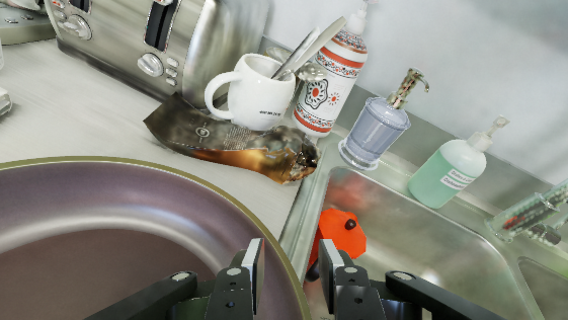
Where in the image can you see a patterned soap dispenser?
[311, 117]

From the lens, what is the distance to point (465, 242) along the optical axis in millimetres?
513

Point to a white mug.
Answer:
(261, 108)

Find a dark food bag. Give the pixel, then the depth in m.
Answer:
[287, 145], 0.380 m

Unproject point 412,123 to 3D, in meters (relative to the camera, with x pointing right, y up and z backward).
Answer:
(0.281, 0.080, -0.566)

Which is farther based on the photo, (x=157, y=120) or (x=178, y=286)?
(x=157, y=120)

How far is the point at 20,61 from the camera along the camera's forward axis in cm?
38.6

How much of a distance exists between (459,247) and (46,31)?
0.842m

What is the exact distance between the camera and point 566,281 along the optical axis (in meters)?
0.497

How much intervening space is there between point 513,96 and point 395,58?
238mm

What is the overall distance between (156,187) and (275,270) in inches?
5.65

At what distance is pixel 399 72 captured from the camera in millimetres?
539

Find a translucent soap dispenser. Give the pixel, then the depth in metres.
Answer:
(378, 116), 0.430 metres

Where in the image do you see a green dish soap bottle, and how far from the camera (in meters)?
(455, 165), 0.445 meters

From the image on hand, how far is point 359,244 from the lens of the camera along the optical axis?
1.567 ft

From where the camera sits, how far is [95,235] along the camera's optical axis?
0.246 meters

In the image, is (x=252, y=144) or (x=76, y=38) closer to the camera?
(x=252, y=144)

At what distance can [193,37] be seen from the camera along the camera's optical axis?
0.357m

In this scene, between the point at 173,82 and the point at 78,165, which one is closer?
the point at 78,165

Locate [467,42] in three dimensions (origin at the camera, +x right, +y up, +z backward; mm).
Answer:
(339, 217, -479)

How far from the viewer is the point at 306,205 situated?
37.8 centimetres

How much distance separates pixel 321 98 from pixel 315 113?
3.2 centimetres
